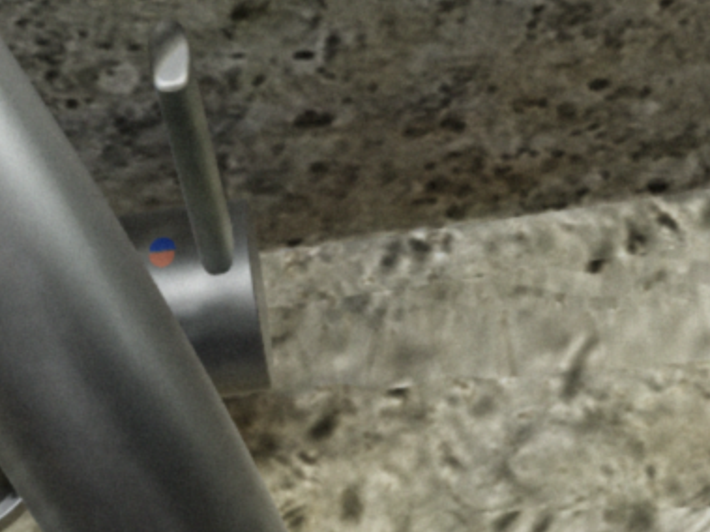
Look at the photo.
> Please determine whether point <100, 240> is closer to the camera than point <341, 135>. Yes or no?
Yes
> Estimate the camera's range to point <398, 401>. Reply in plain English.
It's 55.6 cm away.
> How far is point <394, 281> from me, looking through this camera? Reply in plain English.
About 57.5 cm.
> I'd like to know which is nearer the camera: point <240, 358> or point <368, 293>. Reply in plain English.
Point <240, 358> is in front.
